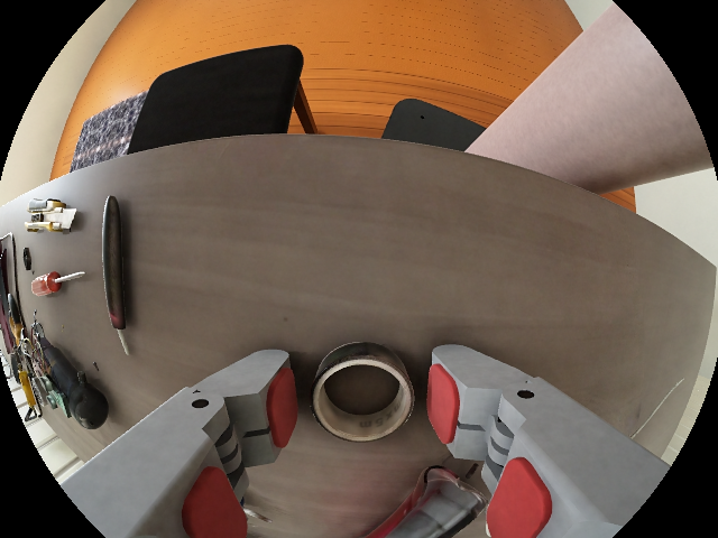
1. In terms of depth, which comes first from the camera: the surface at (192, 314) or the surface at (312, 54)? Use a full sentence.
Looking at the surface at (192, 314) and the surface at (312, 54), the camera sits closer to the surface at (192, 314).
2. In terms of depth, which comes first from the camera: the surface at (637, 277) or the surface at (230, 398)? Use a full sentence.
Looking at the surface at (637, 277) and the surface at (230, 398), the camera sits closer to the surface at (230, 398).
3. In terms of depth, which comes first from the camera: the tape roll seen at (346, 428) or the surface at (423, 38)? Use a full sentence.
Looking at the tape roll seen at (346, 428) and the surface at (423, 38), the camera sits closer to the tape roll seen at (346, 428).
